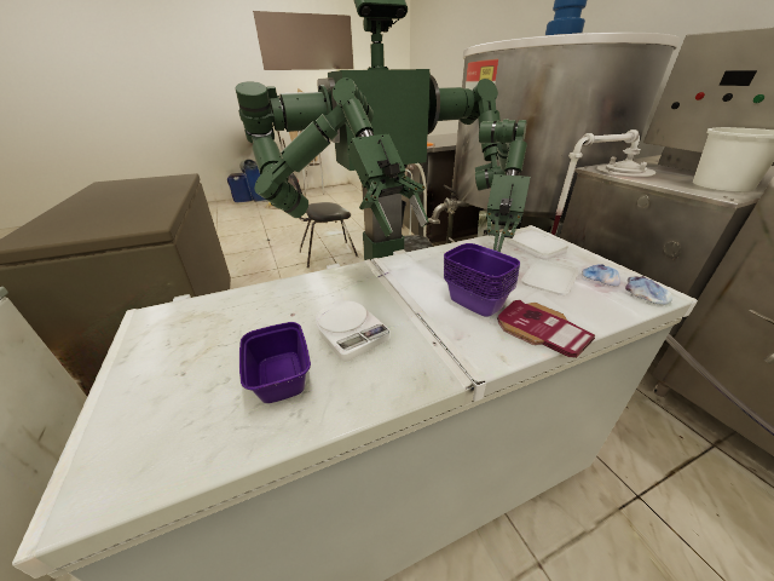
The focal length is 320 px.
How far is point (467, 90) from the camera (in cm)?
117.9
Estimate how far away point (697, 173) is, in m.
1.315
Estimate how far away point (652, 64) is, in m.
1.559
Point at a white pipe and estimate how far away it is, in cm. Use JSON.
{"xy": [588, 139], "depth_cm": 132.8}
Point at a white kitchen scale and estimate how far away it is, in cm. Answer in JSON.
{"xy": [347, 338], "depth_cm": 71.8}
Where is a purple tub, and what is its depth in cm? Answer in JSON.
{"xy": [500, 264], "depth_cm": 82.1}
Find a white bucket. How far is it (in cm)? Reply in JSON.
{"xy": [739, 167], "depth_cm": 118.6}
